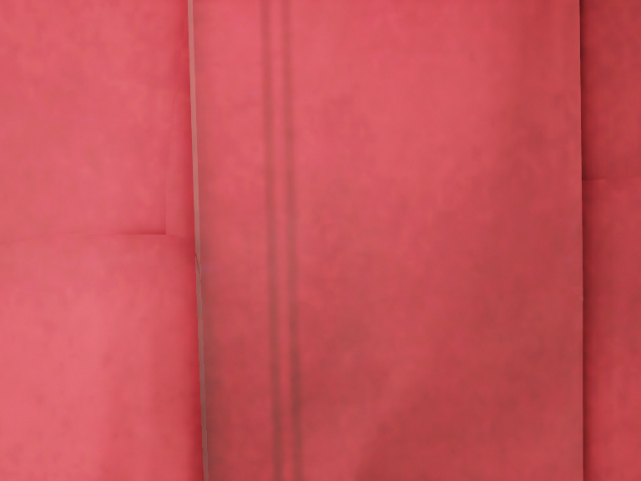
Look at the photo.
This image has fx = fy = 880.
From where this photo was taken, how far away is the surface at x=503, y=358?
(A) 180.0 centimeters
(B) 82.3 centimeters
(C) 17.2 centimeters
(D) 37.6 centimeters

C

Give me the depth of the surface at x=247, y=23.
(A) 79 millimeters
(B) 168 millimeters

B

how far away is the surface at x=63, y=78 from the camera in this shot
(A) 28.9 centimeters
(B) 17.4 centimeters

B

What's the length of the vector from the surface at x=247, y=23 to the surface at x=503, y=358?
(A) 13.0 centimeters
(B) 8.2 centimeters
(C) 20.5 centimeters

B

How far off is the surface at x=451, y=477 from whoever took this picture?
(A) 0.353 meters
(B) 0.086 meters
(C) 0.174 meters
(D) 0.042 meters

C

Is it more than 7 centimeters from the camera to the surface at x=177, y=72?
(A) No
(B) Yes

B

